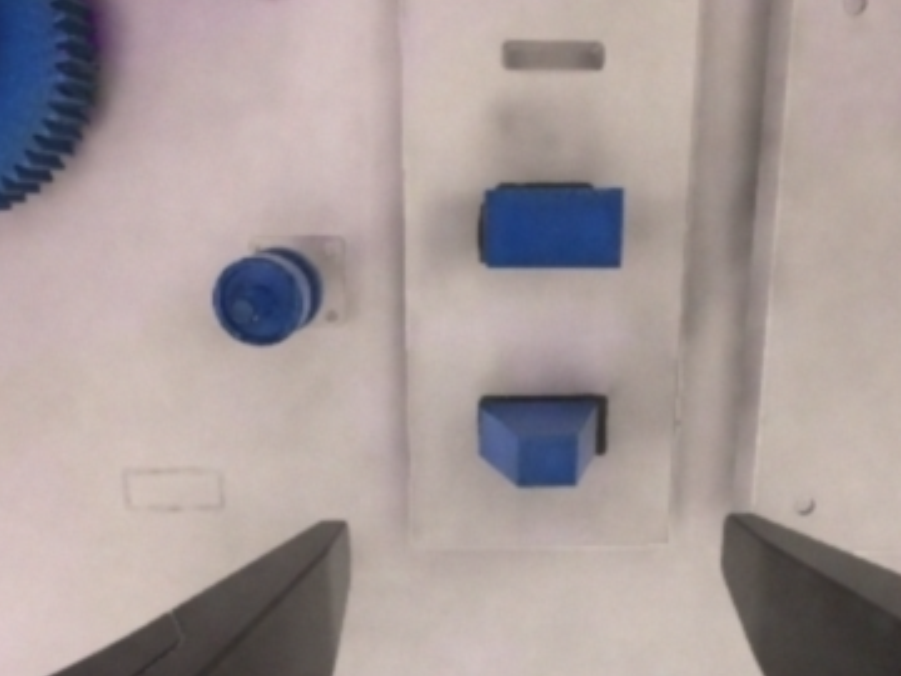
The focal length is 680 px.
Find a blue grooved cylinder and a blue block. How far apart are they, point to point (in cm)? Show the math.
Blue grooved cylinder: at (256, 289), depth: about 10.2 cm
Blue block: at (556, 461), depth: about 11.0 cm
Difference in the image plane: about 5.4 cm
Depth difference = 11.0 - 10.2 = 0.8 cm
Total distance = sqrt(difference in the image plane^2 + depth difference^2) = sqrt(5.4^2 + 0.8^2) = 5.5 cm
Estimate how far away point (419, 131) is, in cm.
11.5
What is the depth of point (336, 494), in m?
0.137
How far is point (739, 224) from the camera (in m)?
0.128
